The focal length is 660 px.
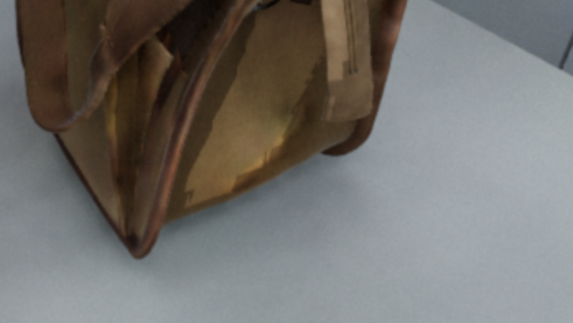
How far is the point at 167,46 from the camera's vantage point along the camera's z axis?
34.4 cm

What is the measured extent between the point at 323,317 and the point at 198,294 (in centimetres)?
7.1

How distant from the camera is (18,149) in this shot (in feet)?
1.463

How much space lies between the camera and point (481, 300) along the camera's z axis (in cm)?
38.6

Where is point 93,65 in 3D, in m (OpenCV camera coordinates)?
(-0.089, -0.044, 0.296)

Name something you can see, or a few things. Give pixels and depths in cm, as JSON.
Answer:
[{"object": "brown bag", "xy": [269, 60], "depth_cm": 34.3}]

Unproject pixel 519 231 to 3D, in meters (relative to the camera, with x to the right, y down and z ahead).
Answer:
(0.144, 0.043, 0.424)

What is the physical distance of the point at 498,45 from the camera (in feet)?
1.871

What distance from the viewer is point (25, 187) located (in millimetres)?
422

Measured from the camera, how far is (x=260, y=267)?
0.390 metres

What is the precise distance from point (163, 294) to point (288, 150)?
10.7 cm

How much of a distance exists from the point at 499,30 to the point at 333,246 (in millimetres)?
307

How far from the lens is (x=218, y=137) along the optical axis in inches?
13.78

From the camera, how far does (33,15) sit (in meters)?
0.336
